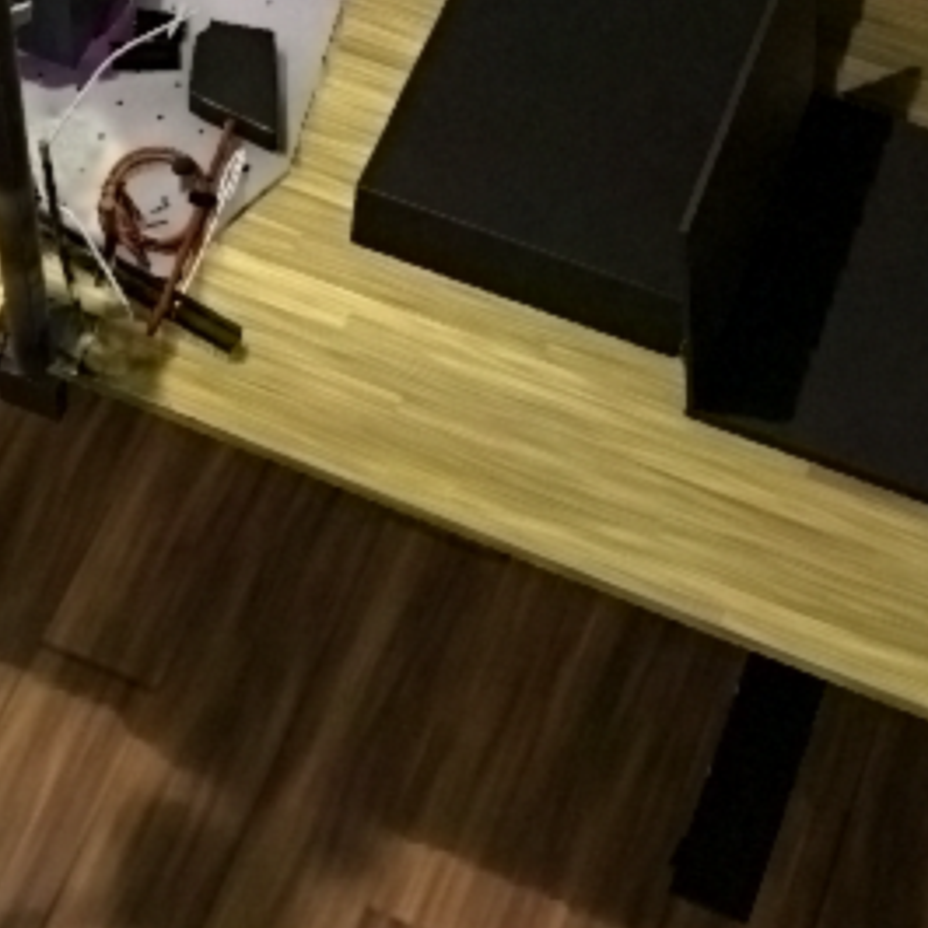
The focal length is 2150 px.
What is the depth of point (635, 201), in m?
1.803
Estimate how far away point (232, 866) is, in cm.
237.2
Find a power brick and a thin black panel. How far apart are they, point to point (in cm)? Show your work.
Power brick: at (236, 92), depth ≈ 191.4 cm
Thin black panel: at (922, 246), depth ≈ 186.0 cm
Gap in the image plane ≈ 60.8 cm
Depth gap = 191.4 - 186.0 = 5.4 cm
Straight-line distance = √(gap in the image plane² + depth gap²) = √(60.8² + 5.4²) = 61.0 cm
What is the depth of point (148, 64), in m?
1.962
